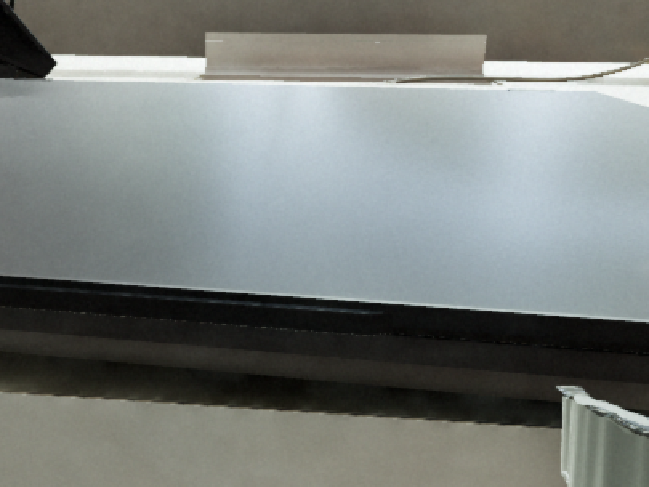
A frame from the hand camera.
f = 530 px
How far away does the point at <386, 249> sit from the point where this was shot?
9 cm.
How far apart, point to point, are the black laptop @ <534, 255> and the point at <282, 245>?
4 cm or so.
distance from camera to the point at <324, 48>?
Somewhere near 68 cm.
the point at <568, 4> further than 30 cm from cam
Yes.
